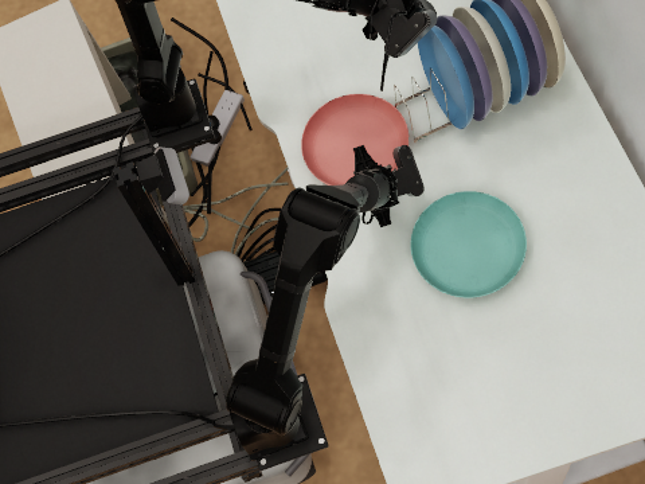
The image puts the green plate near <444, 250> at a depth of 1.76 meters.
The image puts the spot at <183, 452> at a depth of 2.17 meters.
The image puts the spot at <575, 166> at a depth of 1.78 meters.
